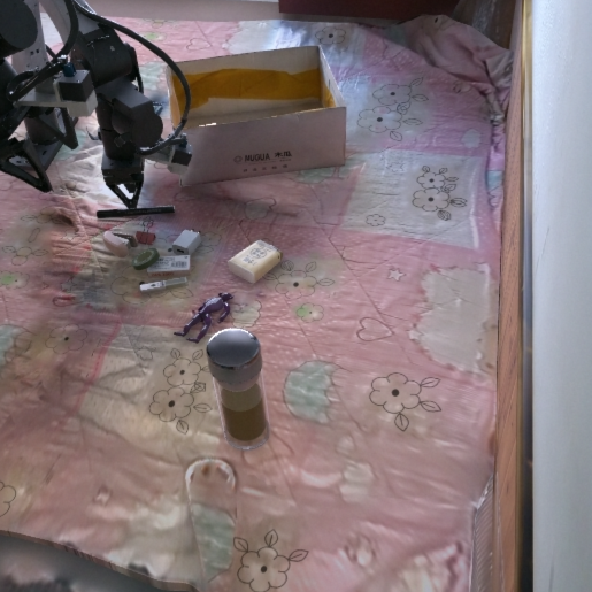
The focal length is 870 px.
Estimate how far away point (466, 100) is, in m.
1.74
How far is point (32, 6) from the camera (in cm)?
143.3
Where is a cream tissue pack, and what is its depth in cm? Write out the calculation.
Location: (250, 262)
Edges: (236, 275), (272, 245)
Apparent span = sqrt((272 - 236)^2 + (275 - 245)^2) = 47 px
Real span ≈ 7.8 cm
Depth = focal length * real span / apparent span = 870 * 7.8 / 47 = 144.4 cm
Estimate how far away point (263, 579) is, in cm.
103.3
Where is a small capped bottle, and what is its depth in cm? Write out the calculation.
Location: (243, 422)
Edges: (219, 415), (267, 407)
Apparent span = sqrt((267 - 219)^2 + (415 - 407)^2) = 49 px
Real span ≈ 6.3 cm
Depth = focal length * real span / apparent span = 870 * 6.3 / 49 = 111.9 cm
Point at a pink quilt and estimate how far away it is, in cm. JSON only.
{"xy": [82, 458], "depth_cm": 117.1}
